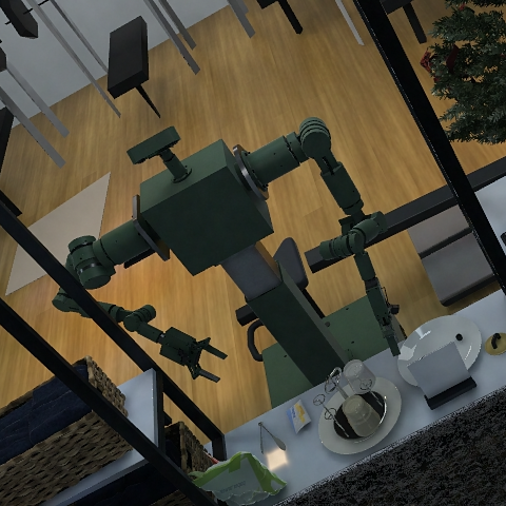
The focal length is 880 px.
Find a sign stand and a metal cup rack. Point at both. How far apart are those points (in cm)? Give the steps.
Sign stand: pixel (436, 381), depth ≈ 254.9 cm
Metal cup rack: pixel (344, 425), depth ≈ 265.5 cm
Difference in the image plane ≈ 31.2 cm
Depth difference = 265.5 − 254.9 = 10.6 cm
Total distance = √(difference in the image plane² + depth difference²) = √(31.2² + 10.6²) = 33.0 cm
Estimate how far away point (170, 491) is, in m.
2.565
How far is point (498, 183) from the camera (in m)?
2.525
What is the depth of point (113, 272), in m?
2.725
